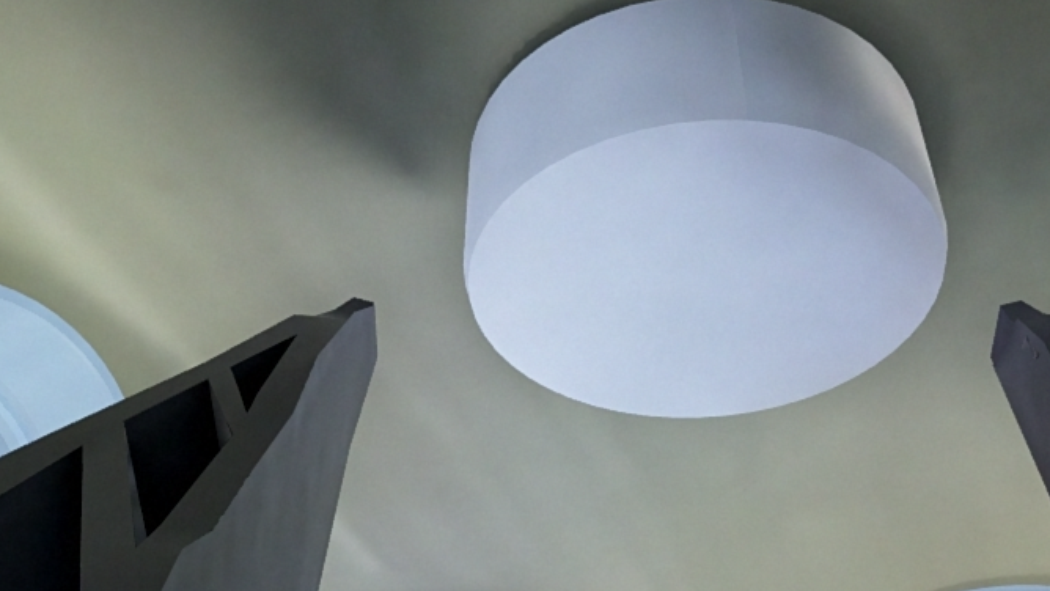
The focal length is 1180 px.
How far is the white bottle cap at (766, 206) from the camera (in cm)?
7.7
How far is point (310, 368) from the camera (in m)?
0.07
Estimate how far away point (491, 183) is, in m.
0.08
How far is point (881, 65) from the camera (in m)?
0.08
